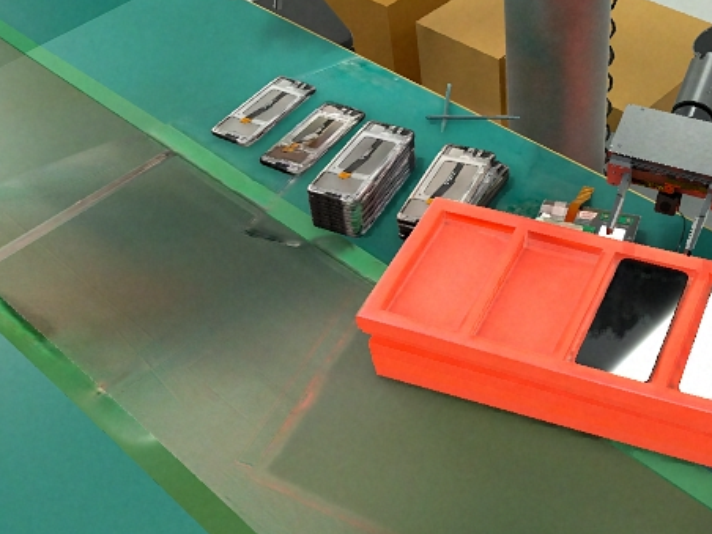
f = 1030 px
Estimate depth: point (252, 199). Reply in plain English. It's roughly 4.7 ft from the lens.
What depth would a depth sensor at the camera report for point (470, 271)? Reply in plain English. About 3.8 ft.
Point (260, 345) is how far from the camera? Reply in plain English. Depth: 4.0 ft.
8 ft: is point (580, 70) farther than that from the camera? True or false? False
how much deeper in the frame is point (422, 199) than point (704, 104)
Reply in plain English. Point (422, 199) sits 0.7 ft further back.
